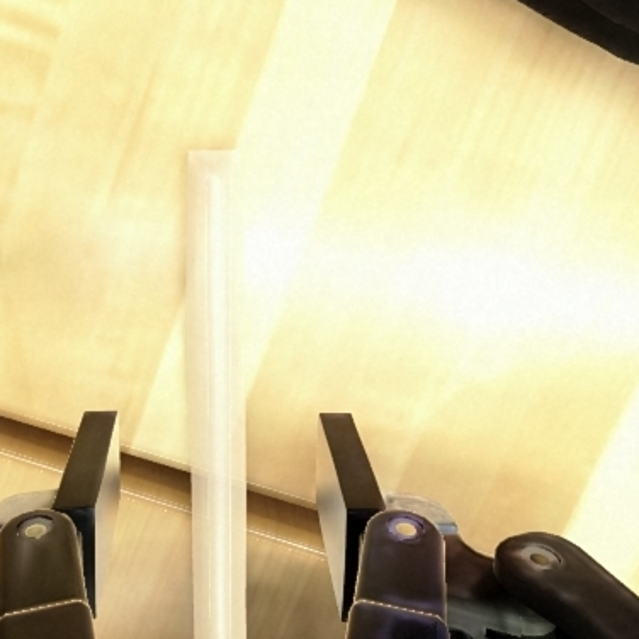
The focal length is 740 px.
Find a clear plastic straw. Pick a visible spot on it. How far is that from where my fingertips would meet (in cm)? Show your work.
Where the fingertips would meet: pixel (218, 448), depth ≈ 16.2 cm
Clear plastic straw: pixel (211, 590), depth ≈ 21.8 cm
Ahead = object depth - fingertip depth = 21.8 - 16.2 = 5.6 cm
Right of the fingertips ≈ -0.2 cm
Down from the fingertips ≈ 5.9 cm
Straight-line distance = √(ahead² + right² + down²) = √(5.6² + (-0.2)² + 5.9²) = 8.1 cm
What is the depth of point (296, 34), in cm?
18.8
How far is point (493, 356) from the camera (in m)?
0.209
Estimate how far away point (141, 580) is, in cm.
22.5
